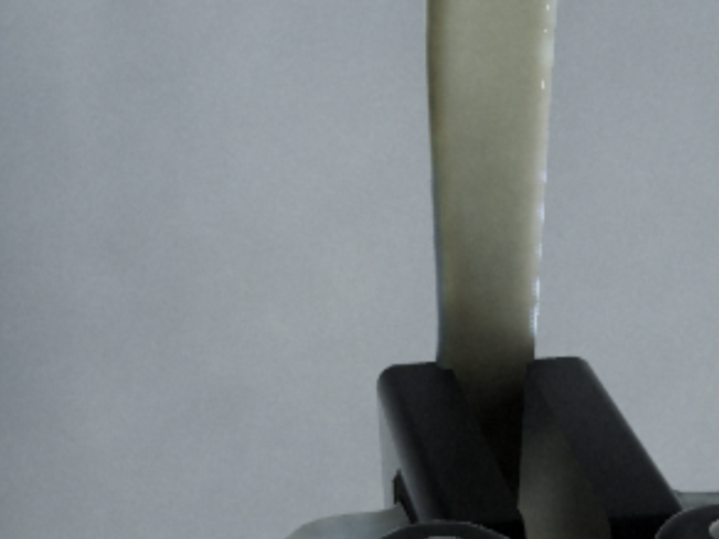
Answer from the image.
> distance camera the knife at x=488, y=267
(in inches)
6.3 inches
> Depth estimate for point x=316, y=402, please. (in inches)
10.3 inches
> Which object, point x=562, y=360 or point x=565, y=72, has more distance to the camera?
point x=565, y=72
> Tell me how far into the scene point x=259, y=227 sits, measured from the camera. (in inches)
9.6 inches
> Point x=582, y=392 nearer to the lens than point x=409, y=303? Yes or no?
yes
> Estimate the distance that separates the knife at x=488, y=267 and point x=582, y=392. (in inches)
0.5 inches
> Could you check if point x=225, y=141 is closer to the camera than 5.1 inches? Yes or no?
no
